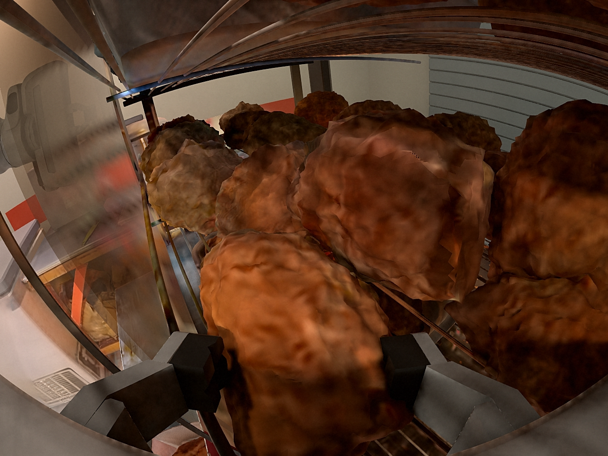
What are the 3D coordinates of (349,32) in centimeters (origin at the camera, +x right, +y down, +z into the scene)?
(2.5, -10.6, 11.8)

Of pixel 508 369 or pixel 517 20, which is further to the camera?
pixel 508 369

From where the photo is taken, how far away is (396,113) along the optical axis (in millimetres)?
80

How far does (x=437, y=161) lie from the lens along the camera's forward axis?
2.66 inches

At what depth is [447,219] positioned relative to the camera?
2.73 inches

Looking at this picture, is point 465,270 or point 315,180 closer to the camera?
point 465,270

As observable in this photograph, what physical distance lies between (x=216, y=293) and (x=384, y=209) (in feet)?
0.200

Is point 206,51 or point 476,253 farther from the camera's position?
point 206,51

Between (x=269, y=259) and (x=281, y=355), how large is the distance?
1.34 inches

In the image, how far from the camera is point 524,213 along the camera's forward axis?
0.067m

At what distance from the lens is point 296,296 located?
76 mm

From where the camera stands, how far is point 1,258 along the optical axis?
0.696m

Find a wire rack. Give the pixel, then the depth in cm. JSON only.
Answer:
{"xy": [163, 299], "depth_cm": 11.0}

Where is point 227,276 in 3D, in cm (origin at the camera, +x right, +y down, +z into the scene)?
(-2.5, 1.6, 8.5)

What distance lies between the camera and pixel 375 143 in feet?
0.241

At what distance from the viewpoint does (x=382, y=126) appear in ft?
0.255

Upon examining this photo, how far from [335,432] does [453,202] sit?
67 mm

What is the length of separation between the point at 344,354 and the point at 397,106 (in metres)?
0.311
